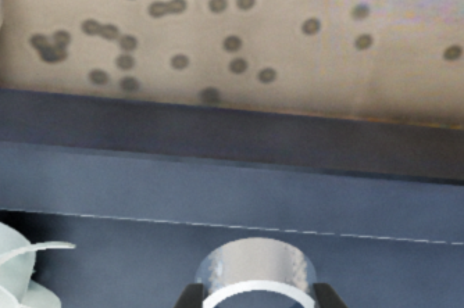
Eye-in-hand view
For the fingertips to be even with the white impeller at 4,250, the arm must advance 29 mm.
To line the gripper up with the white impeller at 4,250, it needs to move 57 mm to the left.
